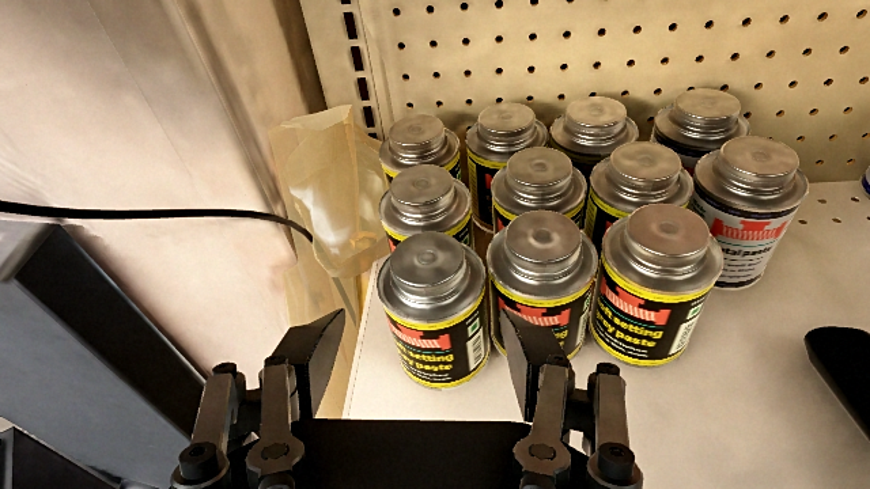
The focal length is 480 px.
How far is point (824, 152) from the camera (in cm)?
42.1
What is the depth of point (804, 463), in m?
0.27
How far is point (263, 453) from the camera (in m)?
0.10
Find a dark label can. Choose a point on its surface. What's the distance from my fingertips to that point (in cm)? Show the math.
Where the fingertips would meet: pixel (422, 313), depth ≈ 20.5 cm
Dark label can: pixel (645, 299), depth ≈ 27.6 cm
Forward = object depth - fingertip depth = 27.6 - 20.5 = 7.1 cm
Right of the fingertips ≈ 12.5 cm
Down from the fingertips ≈ 0.2 cm
Distance = √(forward² + right² + down²) = √(7.1² + 12.5² + 0.2²) = 14.4 cm
